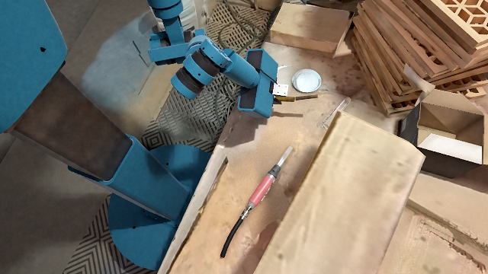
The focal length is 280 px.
[request] Check the length of the thick tan block at pixel (289, 27).
[reply] That's around 226 mm.
[request] Quick check: width of the thick tan block at pixel (289, 27)?
[reply] Looks like 149 mm.
